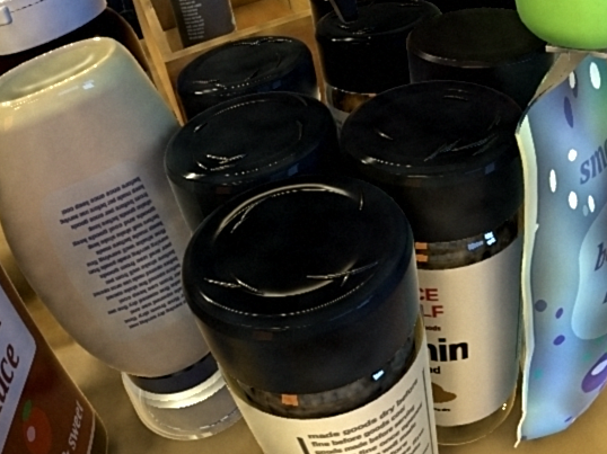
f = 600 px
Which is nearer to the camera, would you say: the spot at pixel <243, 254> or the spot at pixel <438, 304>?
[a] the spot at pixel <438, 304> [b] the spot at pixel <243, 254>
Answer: [b] the spot at pixel <243, 254>
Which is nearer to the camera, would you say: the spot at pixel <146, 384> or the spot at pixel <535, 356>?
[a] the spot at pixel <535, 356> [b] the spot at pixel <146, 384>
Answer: [a] the spot at pixel <535, 356>
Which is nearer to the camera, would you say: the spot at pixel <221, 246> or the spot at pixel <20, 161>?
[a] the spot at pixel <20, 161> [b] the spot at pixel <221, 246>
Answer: [b] the spot at pixel <221, 246>
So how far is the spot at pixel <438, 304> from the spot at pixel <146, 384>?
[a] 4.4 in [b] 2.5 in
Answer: [a] 4.4 in
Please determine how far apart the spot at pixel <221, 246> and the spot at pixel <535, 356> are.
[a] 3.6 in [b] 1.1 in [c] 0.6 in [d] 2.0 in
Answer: [a] 3.6 in
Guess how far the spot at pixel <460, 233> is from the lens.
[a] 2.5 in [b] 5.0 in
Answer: [b] 5.0 in
